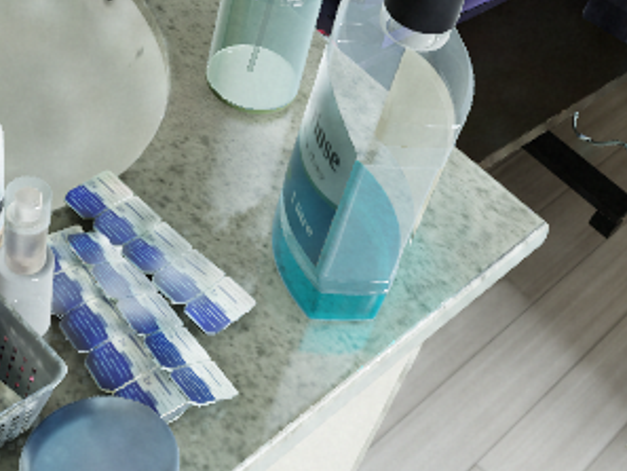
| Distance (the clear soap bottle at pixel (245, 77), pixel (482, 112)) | 34 cm |
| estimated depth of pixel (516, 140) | 102 cm |
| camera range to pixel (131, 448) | 56 cm |
